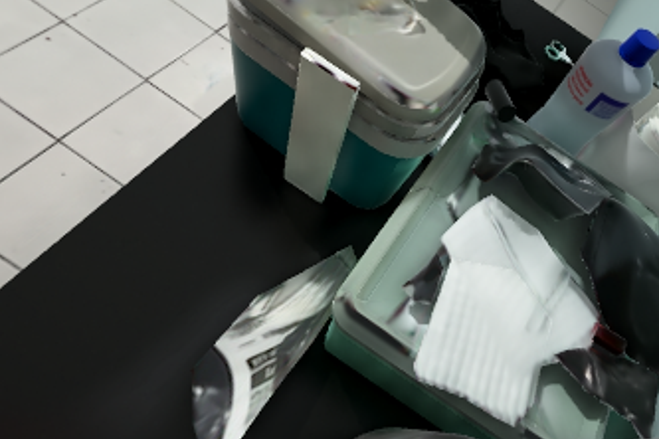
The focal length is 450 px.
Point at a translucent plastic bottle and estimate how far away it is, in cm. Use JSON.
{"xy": [580, 117], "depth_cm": 51.2}
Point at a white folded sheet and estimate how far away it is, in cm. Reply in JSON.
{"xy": [541, 317], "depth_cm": 39.6}
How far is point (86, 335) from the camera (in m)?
0.42
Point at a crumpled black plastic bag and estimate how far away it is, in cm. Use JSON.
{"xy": [620, 269], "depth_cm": 42.8}
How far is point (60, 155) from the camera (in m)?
1.20
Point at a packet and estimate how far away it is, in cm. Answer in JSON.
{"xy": [282, 323], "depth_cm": 44.3}
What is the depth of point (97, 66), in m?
1.34
